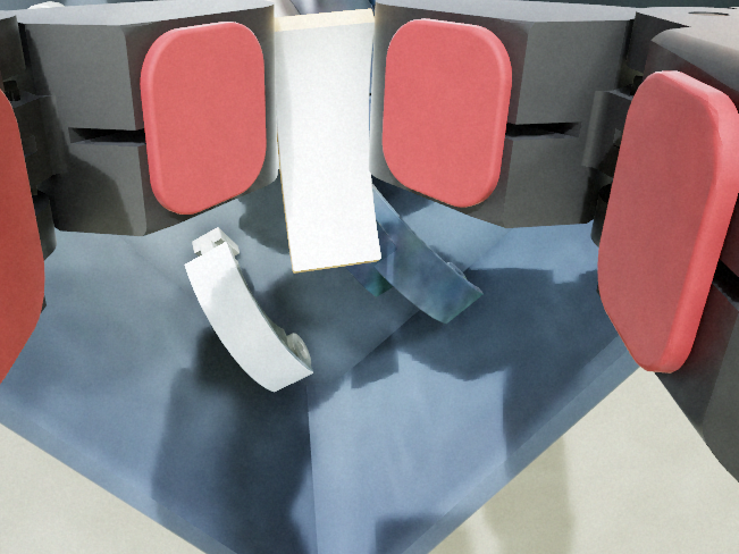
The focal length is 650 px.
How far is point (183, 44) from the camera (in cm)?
11.3
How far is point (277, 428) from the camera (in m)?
0.29
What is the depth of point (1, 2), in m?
0.24
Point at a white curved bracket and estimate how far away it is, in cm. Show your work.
Position in the image: (251, 352)
Opposite edges: (193, 241), (291, 383)
Span in pixels = sqrt((291 - 193)**2 + (383 - 241)**2) = 173 px
Actual span ~ 7.5 cm
Depth = focal length * actual span / span in pixels = 650 * 7.5 / 173 = 28.2 cm
